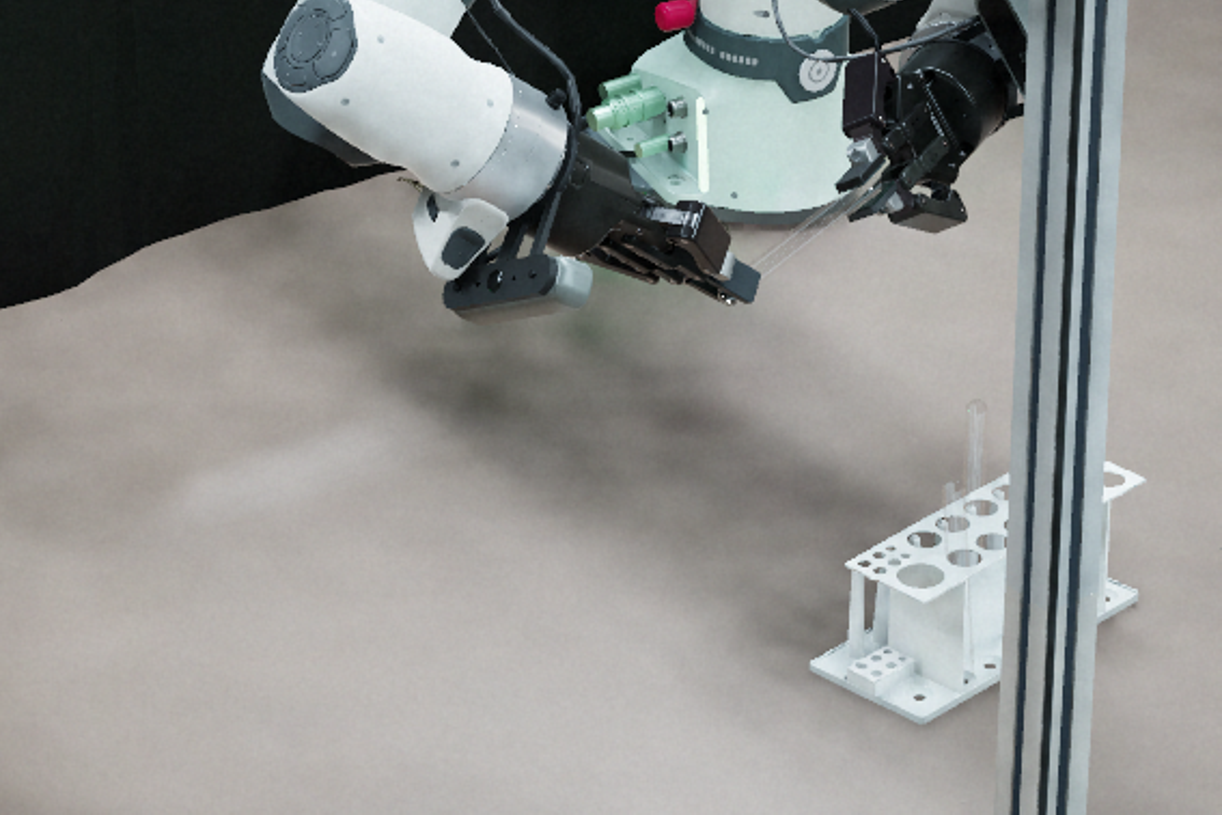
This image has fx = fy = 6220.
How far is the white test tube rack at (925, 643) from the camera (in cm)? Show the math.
Actual size ≈ 12.0 cm
Opposite edges: (890, 537), (977, 693)
Apparent size = √((977 - 890)² + (693 - 537)²) = 179 px
Depth = focal length · actual size / apparent size = 6220 · 12.0 / 179 = 417.0 cm
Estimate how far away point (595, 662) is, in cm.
418.9
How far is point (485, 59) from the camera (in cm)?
480.8
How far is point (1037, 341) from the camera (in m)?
3.597
